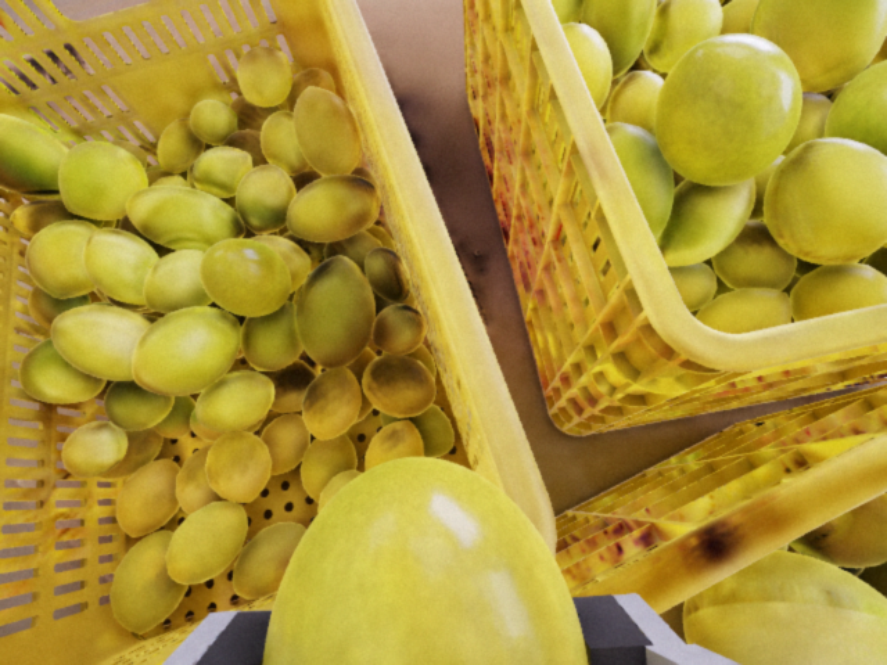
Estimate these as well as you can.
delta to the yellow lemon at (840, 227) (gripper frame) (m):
right 0.203, then up 0.122, then forward 0.110
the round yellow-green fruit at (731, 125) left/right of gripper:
right
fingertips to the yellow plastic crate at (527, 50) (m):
0.314
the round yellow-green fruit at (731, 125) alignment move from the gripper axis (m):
right 0.134, then up 0.160
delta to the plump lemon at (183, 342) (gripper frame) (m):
left 0.170, then up 0.071, then forward 0.207
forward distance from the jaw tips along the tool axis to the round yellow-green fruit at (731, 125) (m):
0.088
